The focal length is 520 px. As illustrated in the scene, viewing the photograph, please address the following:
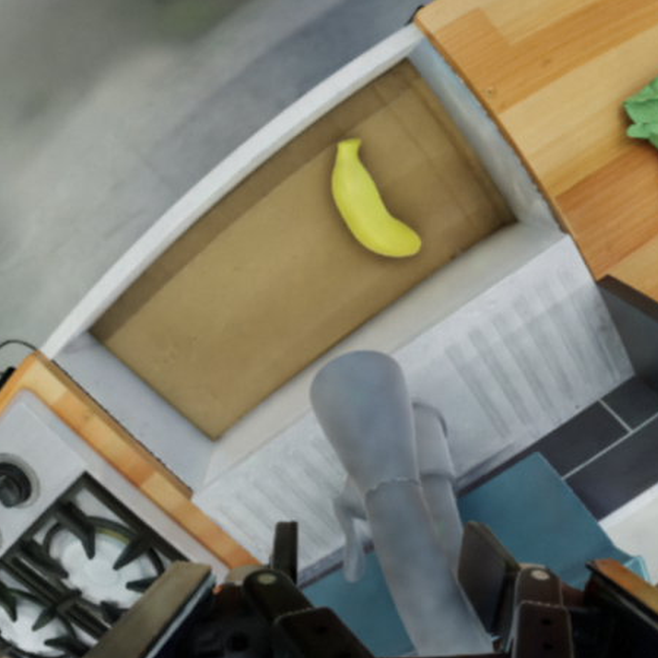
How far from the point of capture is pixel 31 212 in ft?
2.715

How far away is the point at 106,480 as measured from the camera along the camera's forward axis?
1.099 ft

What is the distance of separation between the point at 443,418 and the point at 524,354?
7.0 centimetres

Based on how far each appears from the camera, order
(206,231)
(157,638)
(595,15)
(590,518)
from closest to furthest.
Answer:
(157,638) → (590,518) → (595,15) → (206,231)

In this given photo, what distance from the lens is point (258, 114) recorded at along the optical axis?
808 millimetres

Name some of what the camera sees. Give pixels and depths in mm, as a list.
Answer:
- yellow banana (388, 241): 374 mm

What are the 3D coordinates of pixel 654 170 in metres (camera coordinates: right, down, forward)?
(0.212, -0.121, 0.294)

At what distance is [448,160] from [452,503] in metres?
0.258

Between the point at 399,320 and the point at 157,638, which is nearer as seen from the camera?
the point at 157,638

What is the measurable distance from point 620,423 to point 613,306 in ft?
0.253

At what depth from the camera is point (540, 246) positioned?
1.080 feet

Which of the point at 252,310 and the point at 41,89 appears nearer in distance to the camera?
the point at 252,310

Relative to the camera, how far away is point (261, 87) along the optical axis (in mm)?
795

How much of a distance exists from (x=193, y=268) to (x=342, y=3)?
63.3 cm

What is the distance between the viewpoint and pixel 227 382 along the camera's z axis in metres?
0.433

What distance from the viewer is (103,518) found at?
344 millimetres

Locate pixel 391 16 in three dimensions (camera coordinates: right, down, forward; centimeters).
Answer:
(11.0, -52.8, 76.5)

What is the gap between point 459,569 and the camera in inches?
6.15
